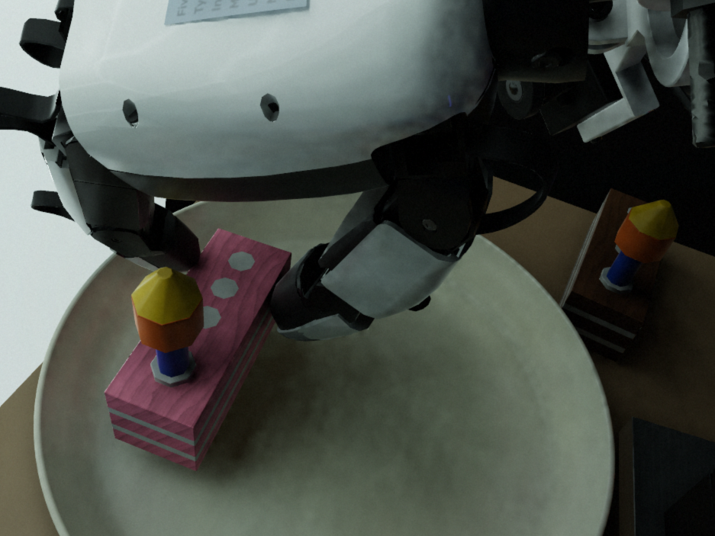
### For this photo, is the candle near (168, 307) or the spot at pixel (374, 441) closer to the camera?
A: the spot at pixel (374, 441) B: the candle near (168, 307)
B: the candle near (168, 307)

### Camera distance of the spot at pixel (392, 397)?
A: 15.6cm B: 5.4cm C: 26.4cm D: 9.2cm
C: 26.4cm

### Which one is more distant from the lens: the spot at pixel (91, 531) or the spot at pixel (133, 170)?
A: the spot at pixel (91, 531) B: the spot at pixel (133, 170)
A: the spot at pixel (91, 531)

